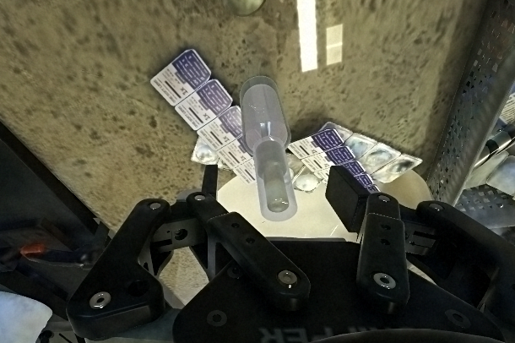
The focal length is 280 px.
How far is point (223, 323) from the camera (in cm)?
6.9
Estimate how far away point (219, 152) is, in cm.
27.3
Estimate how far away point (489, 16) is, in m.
0.187
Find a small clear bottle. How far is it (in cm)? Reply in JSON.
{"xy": [257, 100], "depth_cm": 20.2}
